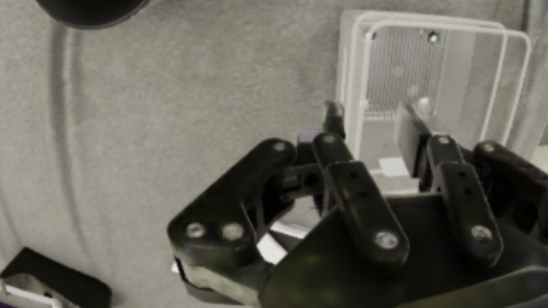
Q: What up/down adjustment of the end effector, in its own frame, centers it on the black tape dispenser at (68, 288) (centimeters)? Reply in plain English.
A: In the gripper's frame, the vertical correction needed to align with the black tape dispenser at (68, 288) is 24.3 centimeters down.
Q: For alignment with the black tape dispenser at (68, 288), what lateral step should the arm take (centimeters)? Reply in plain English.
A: Laterally, the black tape dispenser at (68, 288) lies away from the gripper tips by 32.2 centimeters to the left.
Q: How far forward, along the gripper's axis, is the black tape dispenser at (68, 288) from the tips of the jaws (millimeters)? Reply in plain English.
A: The axial distance from the jaws to the black tape dispenser at (68, 288) is 32 millimeters.
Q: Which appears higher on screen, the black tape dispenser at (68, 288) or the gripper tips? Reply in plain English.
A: In the photo, the gripper tips appear higher than the black tape dispenser at (68, 288).
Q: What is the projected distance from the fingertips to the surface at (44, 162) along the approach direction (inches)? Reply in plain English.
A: Measured along the approach axis, the fingertips are short of the surface at (44, 162) by 2.5 inches.
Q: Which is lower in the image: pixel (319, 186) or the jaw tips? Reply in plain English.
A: Pixel (319, 186) is lower in the image.
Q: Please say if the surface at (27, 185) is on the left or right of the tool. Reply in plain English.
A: The side of the gripper that the surface at (27, 185) is on is the left.
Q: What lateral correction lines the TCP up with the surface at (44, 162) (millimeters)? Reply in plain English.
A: To be in line with the surface at (44, 162), the fingertips should slide 290 millimeters to the left.
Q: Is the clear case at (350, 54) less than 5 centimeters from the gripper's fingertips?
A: yes
